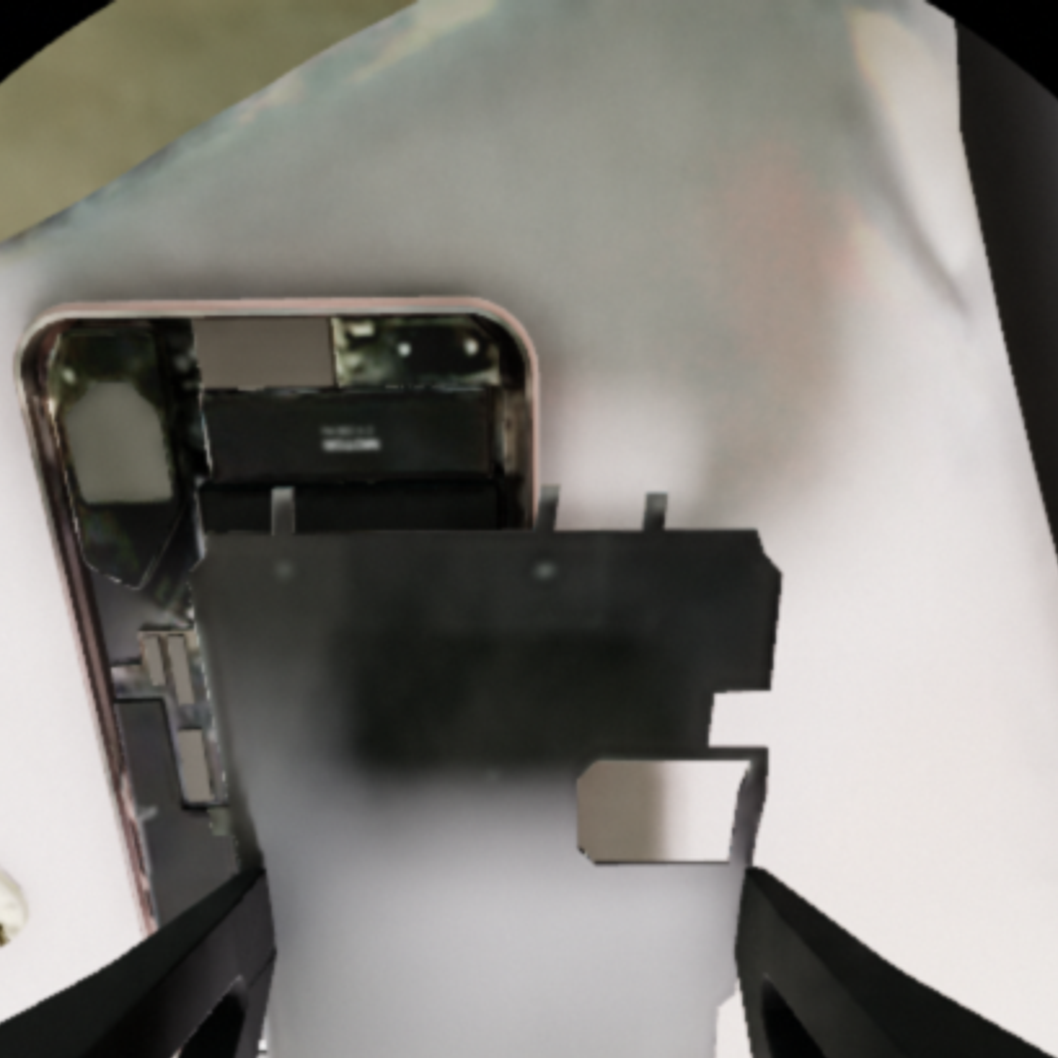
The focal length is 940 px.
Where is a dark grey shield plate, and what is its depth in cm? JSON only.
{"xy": [453, 999], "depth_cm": 13.6}
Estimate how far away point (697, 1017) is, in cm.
13.7
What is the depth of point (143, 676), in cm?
16.5
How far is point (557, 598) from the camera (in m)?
0.110
